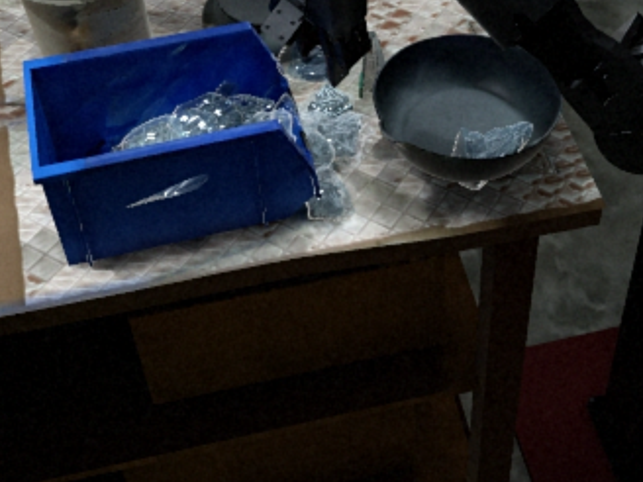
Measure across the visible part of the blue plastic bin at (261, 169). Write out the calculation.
True size ≈ 19.7 cm
Edges: (144, 39), (188, 238)
Size in pixels = √((188 - 144)² + (238 - 39)²) = 204 px
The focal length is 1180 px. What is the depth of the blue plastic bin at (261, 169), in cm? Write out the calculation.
Depth = focal length · true size / size in pixels = 1180 · 19.7 / 204 = 114.0 cm
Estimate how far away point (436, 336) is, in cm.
154.5
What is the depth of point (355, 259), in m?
1.159
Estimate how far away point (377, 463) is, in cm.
180.3
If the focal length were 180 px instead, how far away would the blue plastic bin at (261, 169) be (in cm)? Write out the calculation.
Depth = focal length · true size / size in pixels = 180 · 19.7 / 204 = 17.4 cm
